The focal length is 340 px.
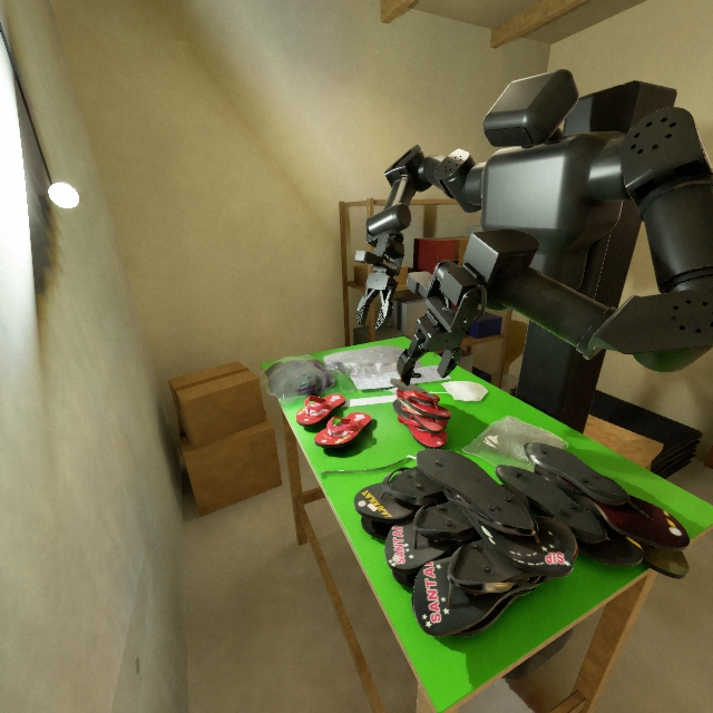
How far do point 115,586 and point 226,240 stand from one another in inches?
59.14

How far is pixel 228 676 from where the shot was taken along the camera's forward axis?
3.539ft

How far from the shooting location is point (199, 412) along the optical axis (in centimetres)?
151.5

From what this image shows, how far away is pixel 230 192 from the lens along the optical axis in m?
1.669

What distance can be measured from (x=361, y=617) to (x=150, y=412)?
1.146m

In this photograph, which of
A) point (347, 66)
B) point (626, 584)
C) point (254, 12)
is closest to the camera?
point (626, 584)

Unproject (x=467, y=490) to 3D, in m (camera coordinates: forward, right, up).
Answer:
(0.511, 0.167, -0.202)

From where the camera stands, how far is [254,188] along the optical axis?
5.615 feet

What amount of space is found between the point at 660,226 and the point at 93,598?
1.074 m

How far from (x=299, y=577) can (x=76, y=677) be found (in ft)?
3.330

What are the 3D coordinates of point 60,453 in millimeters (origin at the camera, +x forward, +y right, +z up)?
(565, -491, -162)

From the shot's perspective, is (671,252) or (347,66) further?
(347,66)

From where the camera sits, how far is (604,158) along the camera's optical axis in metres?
0.590

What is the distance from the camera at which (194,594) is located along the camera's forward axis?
51.92 inches

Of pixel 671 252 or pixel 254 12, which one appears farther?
pixel 254 12

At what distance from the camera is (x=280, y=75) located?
160.1 centimetres

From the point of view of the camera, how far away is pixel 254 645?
115.5 cm

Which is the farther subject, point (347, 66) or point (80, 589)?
point (347, 66)

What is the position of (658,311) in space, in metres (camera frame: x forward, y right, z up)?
(0.429, 0.381, 0.057)

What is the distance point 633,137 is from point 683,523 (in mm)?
623

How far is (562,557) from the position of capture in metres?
0.421

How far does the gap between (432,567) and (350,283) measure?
5.657 ft

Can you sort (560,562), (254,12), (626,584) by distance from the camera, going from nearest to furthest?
1. (560,562)
2. (626,584)
3. (254,12)
